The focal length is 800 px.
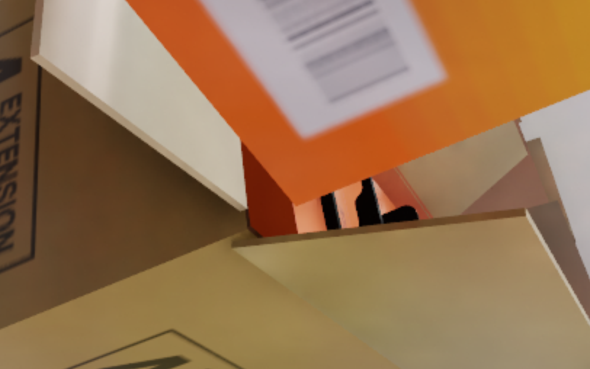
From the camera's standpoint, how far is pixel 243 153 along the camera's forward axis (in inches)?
9.91

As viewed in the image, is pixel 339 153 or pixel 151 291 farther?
pixel 151 291

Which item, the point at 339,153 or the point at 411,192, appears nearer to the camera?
the point at 339,153

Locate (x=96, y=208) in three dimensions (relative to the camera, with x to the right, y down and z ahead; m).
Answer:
(-0.045, 0.005, 0.183)

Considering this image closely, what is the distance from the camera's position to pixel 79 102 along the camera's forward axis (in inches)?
8.06

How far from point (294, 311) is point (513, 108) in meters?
0.111

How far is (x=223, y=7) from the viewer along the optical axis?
0.082 metres

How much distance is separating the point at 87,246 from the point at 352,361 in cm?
8.6

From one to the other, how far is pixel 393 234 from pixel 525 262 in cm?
2.8

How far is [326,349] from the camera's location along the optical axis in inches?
8.51

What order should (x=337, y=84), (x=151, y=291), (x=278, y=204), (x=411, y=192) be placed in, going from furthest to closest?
(x=411, y=192) → (x=278, y=204) → (x=151, y=291) → (x=337, y=84)

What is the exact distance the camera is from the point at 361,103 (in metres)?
0.093

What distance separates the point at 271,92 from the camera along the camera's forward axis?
91 millimetres

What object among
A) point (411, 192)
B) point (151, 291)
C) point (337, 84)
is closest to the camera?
point (337, 84)

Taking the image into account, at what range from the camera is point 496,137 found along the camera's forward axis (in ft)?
1.218

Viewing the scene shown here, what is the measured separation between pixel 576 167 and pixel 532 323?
0.402 m

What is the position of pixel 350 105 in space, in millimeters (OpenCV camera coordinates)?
(7, -9, 93)

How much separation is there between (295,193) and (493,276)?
0.075 meters

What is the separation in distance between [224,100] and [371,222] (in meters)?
0.158

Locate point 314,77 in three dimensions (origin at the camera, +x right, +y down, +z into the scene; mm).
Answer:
(2, -12, 89)

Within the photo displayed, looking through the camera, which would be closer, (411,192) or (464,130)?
(464,130)

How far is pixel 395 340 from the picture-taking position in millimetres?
211

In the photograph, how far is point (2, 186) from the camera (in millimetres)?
203
